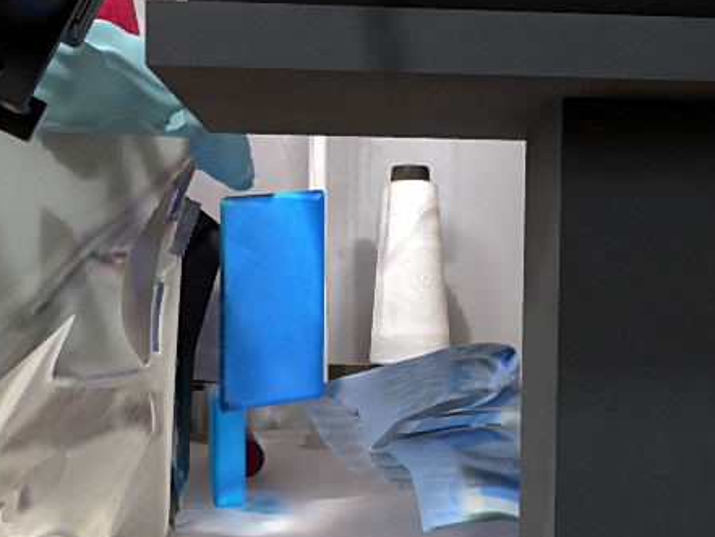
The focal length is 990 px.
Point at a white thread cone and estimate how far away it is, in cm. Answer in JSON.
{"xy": [404, 333], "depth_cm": 86.9}
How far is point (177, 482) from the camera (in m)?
0.575
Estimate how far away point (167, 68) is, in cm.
18.8
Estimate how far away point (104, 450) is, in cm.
54.2
